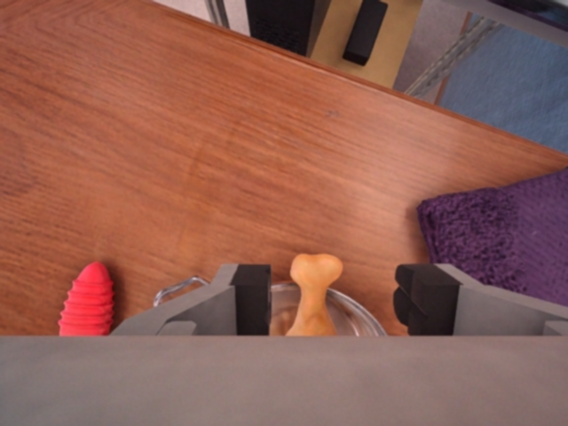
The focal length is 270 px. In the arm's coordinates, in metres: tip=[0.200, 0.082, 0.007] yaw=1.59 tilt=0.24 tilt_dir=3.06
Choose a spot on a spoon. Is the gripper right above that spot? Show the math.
Spoon: at (83, 313)
Spot straight below the gripper: (320, 272)
Gap right in the image: about -0.115 m
Gap up in the image: about -0.026 m
Image right, in the arm's axes = (cos(yaw), sin(yaw)) = (cos(1.59), sin(1.59)) = (-0.019, 1.000)
Image up, in the arm's axes = (-sin(yaw), cos(yaw)) = (-1.000, -0.019)
Move = gap right * image right + gap up * image up = -0.115 * (-0.019, 1.000) + (-0.026) * (-1.000, -0.019) = (0.028, -0.115) m
Goal = tip + move = (0.200, 0.082) + (0.028, -0.115) = (0.228, -0.033) m
Distance to move = sqrt(0.028^2 + (-0.115)^2) = 0.118 m
Lined up (within 0.02 m)? 0.118 >= 0.02, so no
